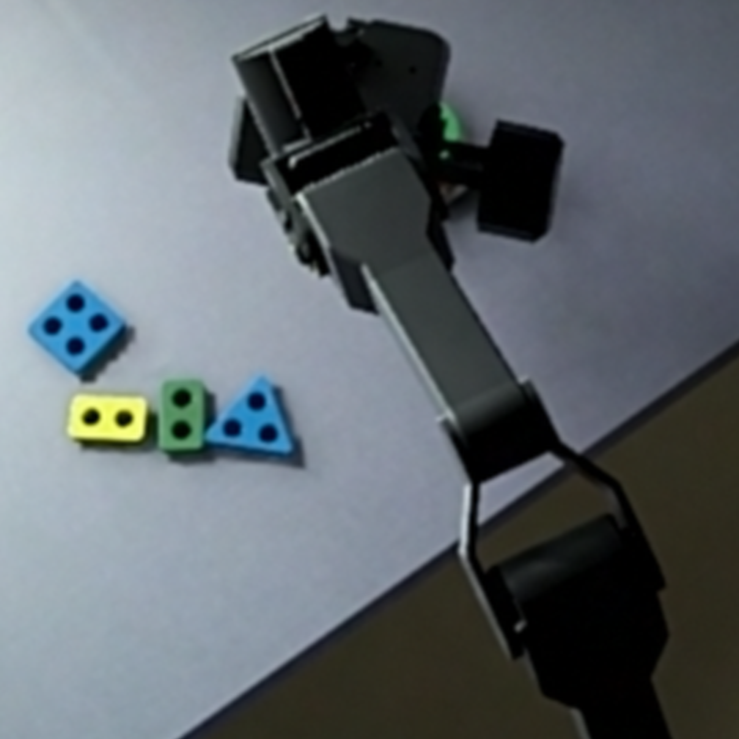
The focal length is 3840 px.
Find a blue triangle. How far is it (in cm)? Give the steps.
Pixel: (256, 446)
Opposite edges: (206, 439), (279, 413)
Apparent size = sqrt((279 - 206)**2 + (439 - 413)**2) = 77 px
Real size ~ 4.6 cm
Depth = focal length * real size / apparent size = 3840 * 4.6 / 77 = 229.4 cm
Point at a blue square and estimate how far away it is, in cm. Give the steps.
Pixel: (70, 322)
Opposite edges: (49, 353), (101, 302)
Apparent size = sqrt((101 - 49)**2 + (353 - 302)**2) = 73 px
Real size ~ 4.4 cm
Depth = focal length * real size / apparent size = 3840 * 4.4 / 73 = 231.5 cm
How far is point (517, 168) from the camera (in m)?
2.14
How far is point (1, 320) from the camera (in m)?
2.34
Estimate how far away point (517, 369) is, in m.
2.28
